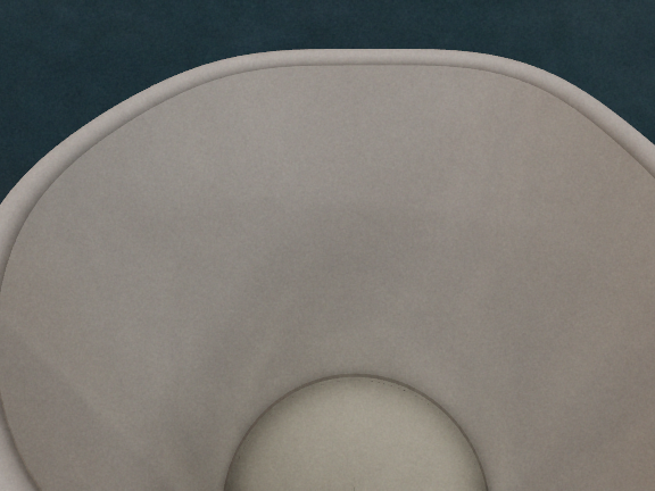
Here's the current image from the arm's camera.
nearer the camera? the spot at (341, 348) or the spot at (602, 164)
spot at (602, 164)
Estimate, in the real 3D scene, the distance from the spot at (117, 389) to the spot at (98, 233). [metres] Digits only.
0.020
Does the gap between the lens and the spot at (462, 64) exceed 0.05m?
yes
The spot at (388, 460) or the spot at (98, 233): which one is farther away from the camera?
spot at (388, 460)
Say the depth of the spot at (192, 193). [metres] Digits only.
0.081
